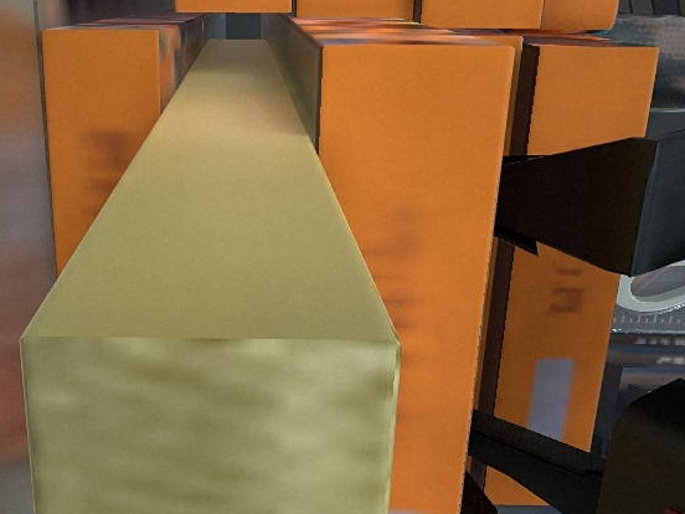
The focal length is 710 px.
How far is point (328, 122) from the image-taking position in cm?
10.7

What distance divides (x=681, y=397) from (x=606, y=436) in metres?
0.41

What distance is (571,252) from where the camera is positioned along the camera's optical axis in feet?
0.40

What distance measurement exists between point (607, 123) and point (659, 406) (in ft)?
0.28

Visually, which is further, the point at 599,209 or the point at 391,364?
the point at 599,209

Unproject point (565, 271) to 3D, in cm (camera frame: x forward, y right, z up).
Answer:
(19.5, 5.6, -0.3)

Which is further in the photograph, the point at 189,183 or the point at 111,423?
the point at 189,183

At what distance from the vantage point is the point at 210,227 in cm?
6.6

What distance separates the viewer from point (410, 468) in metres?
0.13

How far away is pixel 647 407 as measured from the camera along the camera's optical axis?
0.392 feet

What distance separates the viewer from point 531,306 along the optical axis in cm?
19.8

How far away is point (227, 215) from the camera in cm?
7.0

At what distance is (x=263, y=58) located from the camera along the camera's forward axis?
22.0cm

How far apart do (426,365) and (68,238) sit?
98mm

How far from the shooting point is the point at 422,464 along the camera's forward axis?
0.431ft

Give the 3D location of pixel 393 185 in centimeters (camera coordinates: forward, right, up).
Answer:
(11.2, 0.8, 1.1)

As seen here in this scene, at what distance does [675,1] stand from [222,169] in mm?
374

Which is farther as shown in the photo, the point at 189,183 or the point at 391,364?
the point at 189,183

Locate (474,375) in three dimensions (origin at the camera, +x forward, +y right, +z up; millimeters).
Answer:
(126, 21, -20)

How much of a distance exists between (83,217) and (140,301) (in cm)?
13.1

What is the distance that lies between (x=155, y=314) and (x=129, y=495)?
0.043 feet

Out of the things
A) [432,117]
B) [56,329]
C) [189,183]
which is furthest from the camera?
[432,117]

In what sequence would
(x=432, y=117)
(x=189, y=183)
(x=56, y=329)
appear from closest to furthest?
1. (x=56, y=329)
2. (x=189, y=183)
3. (x=432, y=117)
